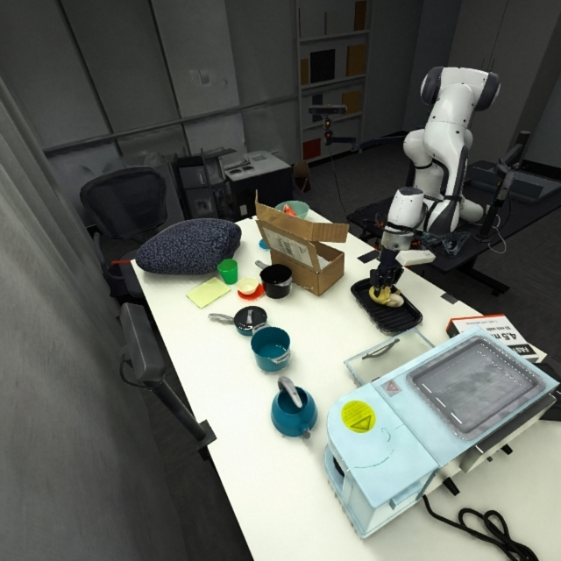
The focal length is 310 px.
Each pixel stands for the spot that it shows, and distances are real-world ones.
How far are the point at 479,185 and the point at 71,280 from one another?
2.161 meters

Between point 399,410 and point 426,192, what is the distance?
3.543 ft

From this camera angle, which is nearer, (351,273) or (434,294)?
(434,294)

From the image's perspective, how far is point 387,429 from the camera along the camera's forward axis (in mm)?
547

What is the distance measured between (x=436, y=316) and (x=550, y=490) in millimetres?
493

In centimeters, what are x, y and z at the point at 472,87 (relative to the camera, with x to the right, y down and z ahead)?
(56.1, -56.3, 89.3)

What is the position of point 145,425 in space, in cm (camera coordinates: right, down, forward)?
(-64.5, 69.1, 146.0)

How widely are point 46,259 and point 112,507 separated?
0.857 metres

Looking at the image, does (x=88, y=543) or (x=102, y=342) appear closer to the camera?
(x=88, y=543)

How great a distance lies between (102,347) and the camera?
1.300m

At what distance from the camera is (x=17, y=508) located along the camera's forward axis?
42.9 cm

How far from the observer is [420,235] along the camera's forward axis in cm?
142.5

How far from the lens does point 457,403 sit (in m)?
0.583

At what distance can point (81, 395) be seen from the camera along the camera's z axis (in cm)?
86.2

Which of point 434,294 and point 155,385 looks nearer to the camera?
point 155,385

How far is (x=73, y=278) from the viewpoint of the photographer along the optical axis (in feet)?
4.437

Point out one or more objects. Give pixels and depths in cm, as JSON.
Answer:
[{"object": "light blue toaster oven", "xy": [463, 404], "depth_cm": 58.0}, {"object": "brown box", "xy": [301, 249], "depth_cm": 98.9}, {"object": "dark blue speckled cushion", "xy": [195, 239], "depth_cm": 117.5}, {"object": "black pot", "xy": [280, 273], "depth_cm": 117.3}, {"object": "teal pot", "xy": [272, 359], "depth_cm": 83.2}, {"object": "teal kettle", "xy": [300, 420], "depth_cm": 72.2}]

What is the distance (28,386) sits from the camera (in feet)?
1.978
